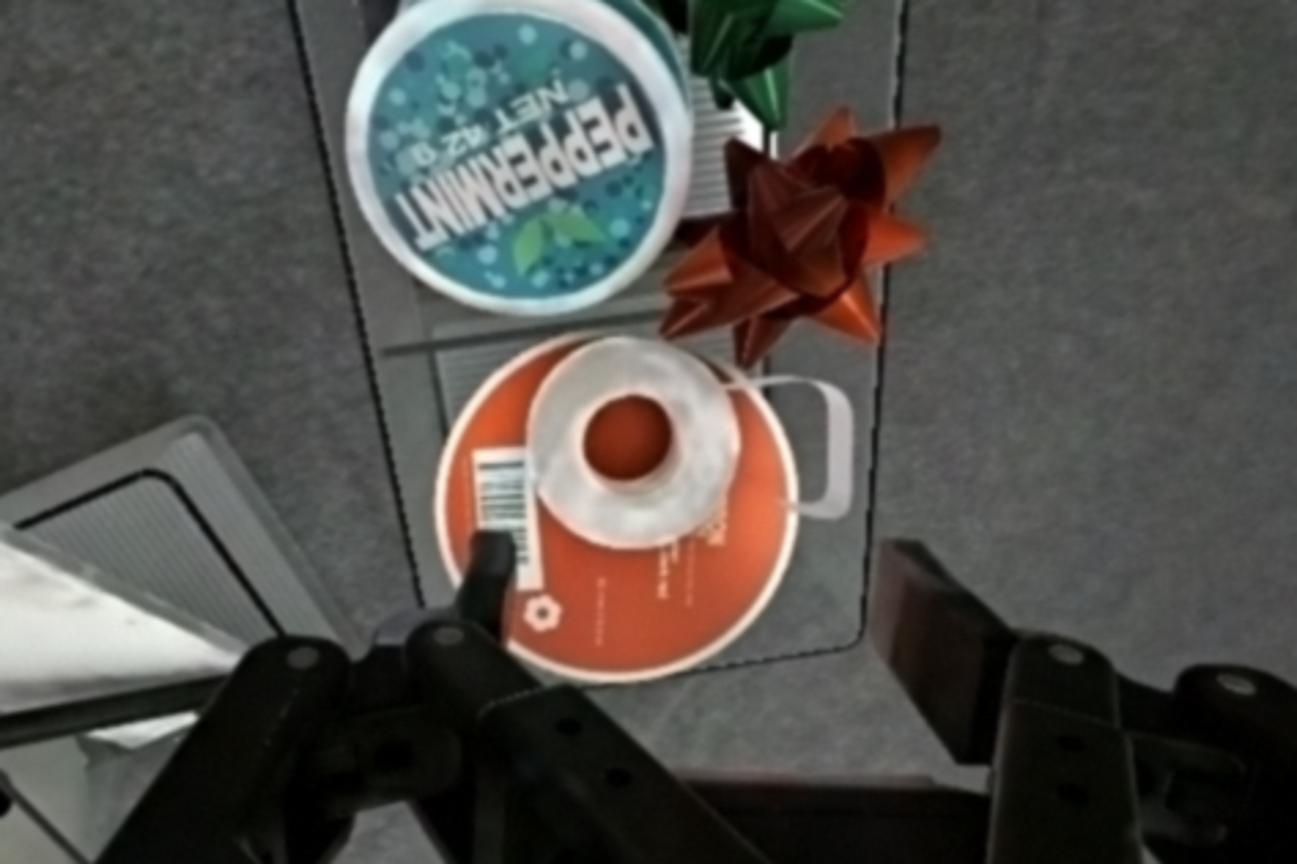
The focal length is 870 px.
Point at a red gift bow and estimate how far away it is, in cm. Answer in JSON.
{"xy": [774, 261], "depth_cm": 19.0}
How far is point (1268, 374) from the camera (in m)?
0.300
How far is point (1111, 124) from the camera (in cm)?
25.8
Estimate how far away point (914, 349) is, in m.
0.284
